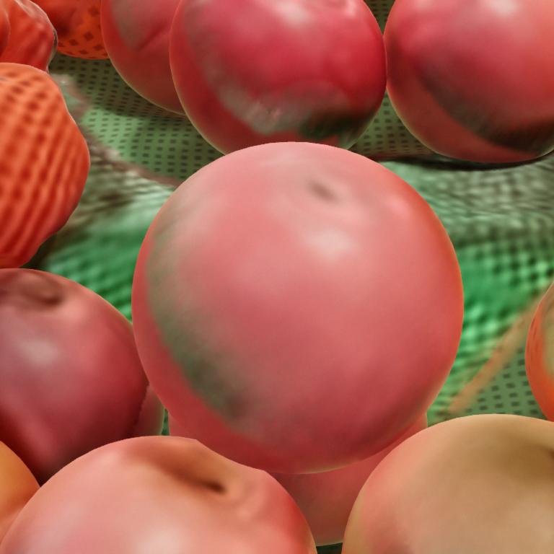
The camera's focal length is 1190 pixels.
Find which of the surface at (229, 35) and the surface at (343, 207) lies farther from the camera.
The surface at (229, 35).

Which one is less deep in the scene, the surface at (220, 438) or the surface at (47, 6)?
The surface at (220, 438).

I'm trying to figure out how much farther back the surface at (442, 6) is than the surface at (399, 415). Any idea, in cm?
16 centimetres.

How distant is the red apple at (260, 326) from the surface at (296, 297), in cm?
1 centimetre.

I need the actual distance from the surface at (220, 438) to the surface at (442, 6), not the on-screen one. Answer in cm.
22 centimetres.

